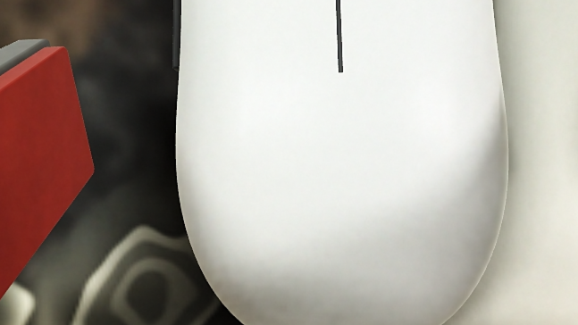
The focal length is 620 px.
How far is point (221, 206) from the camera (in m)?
0.093
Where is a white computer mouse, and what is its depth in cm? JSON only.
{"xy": [373, 157], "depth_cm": 8.9}
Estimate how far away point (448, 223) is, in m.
0.092
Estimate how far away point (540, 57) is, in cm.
12.2
